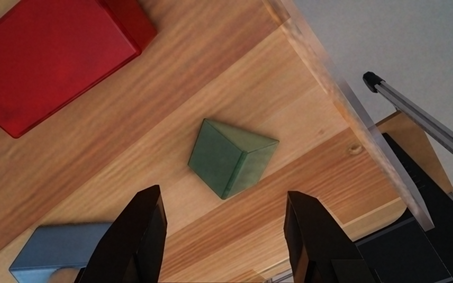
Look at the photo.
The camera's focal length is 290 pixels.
Input: With the gripper opened to 2 centimetres, will the green roof block at (225,154) fit between the fingers?
[1] No
[2] Yes
Output: 1
Input: Need depth of the green roof block at (225,154) from the camera.
[1] 13 centimetres
[2] 27 centimetres
Output: 1
